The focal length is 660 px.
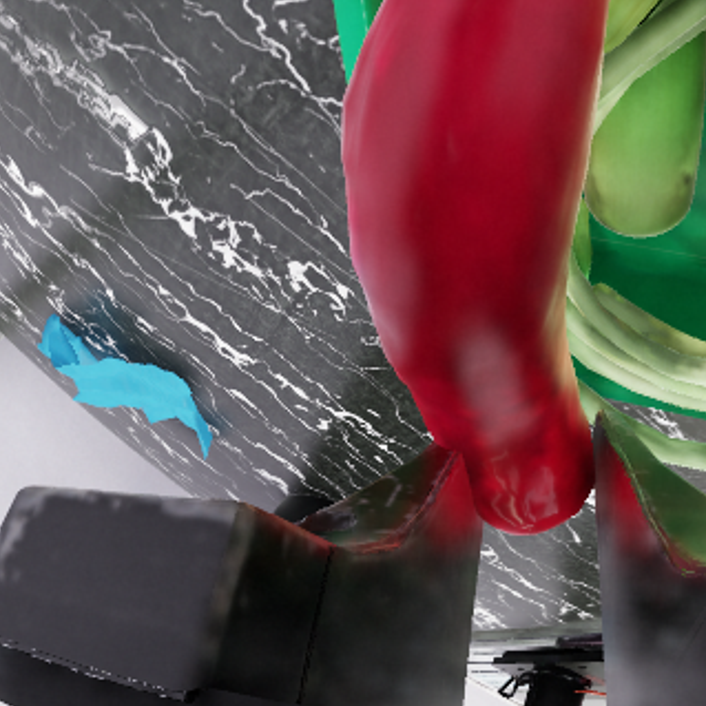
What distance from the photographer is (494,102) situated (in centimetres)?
5.0

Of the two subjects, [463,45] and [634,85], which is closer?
[463,45]

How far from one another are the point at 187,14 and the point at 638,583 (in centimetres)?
29.9

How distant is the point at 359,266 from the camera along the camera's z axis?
7.1 cm

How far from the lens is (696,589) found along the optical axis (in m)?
0.05

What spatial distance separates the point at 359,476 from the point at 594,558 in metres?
0.20

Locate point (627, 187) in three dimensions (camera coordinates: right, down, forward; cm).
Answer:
(8.2, -5.2, 18.3)

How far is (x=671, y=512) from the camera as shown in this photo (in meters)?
0.08

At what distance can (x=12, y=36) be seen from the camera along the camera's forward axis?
0.36 m

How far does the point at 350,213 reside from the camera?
0.221 feet

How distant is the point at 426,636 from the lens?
0.09 m

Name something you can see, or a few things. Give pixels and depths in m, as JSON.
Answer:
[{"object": "crumpled blue sheet", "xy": [63, 350], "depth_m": 0.592}]

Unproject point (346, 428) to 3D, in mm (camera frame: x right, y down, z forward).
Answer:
(-5, 54, 474)

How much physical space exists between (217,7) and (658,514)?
10.95 inches

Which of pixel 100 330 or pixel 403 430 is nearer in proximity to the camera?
pixel 403 430

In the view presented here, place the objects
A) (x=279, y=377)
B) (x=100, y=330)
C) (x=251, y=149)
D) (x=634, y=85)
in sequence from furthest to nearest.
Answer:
(x=100, y=330)
(x=279, y=377)
(x=251, y=149)
(x=634, y=85)

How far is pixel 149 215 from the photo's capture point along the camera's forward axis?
40.9 cm

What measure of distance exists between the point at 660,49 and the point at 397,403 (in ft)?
1.00
